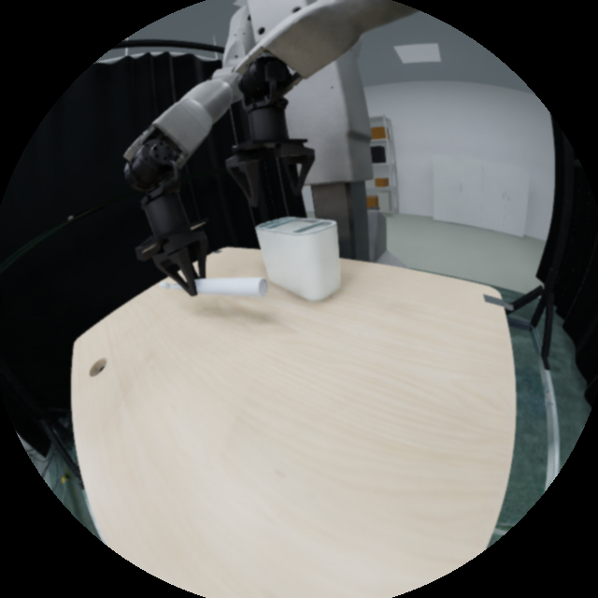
Give me the depth of the surface at (296, 536). (Unit: centimetres) -> roughly 8.5 centimetres
Compute the depth of the white toothbrush at (218, 288) in camera coordinates. (Unit: centimetres) -> roughly 27.9 centimetres
Compute the depth of the toothbrush holder at (320, 276) in camera coordinates. (Unit: centimetres) -> roughly 30.9 centimetres
